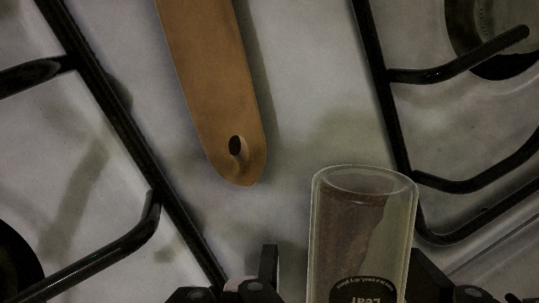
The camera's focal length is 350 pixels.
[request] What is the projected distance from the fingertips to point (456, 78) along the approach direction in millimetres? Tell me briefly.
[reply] Around 52 millimetres to go.
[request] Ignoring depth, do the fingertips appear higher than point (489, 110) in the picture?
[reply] No.
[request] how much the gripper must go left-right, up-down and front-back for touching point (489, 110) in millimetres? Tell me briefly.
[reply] That's 107 millimetres right, 71 millimetres up and 68 millimetres forward.
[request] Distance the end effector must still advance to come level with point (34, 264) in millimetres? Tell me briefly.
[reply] 37 millimetres along the approach axis.
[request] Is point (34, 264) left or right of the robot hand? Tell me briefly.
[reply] It's left for point (34, 264).
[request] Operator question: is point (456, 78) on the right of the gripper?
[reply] yes
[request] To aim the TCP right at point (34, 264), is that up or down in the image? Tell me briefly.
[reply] Direction: down.
